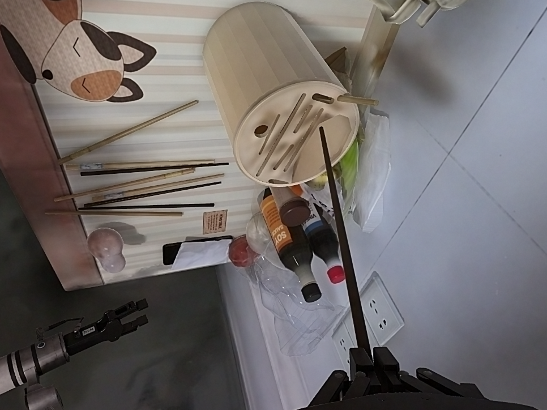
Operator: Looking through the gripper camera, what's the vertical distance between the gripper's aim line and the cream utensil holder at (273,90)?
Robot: 0.192 m up
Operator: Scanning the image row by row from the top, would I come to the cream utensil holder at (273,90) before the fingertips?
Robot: yes
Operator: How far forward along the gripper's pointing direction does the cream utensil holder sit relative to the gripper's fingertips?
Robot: 0.151 m
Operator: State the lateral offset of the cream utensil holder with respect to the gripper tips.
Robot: 0.052 m left
